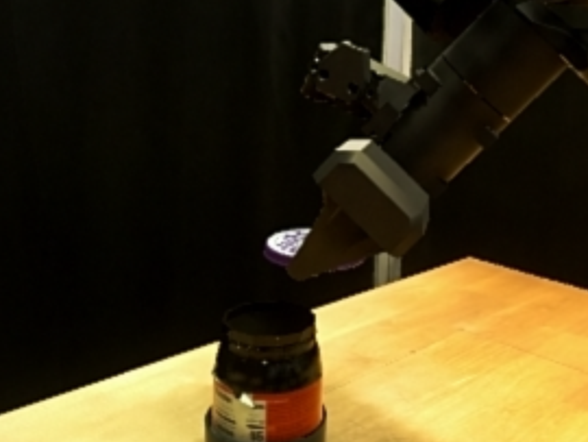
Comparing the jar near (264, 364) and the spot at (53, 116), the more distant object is the spot at (53, 116).
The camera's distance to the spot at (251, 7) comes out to 992 mm.
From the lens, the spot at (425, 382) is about 672 mm away.
